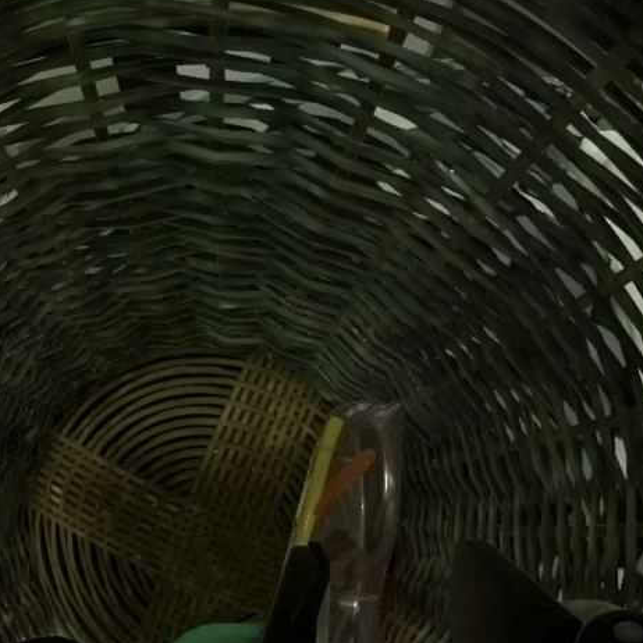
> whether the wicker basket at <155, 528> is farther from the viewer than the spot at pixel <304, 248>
Yep.
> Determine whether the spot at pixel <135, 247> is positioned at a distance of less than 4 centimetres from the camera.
Nope.
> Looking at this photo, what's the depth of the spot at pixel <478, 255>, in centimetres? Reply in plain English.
From where the picture was taken, the spot at pixel <478, 255> is about 7.6 centimetres away.
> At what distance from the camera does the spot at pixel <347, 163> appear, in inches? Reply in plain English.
The spot at pixel <347, 163> lies at roughly 2.9 inches from the camera.
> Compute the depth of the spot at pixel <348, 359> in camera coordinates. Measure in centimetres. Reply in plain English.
The distance between the lens and the spot at pixel <348, 359> is 13.7 centimetres.
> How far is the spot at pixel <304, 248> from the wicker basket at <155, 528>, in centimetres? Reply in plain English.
The spot at pixel <304, 248> and the wicker basket at <155, 528> sit about 12.6 centimetres from each other.
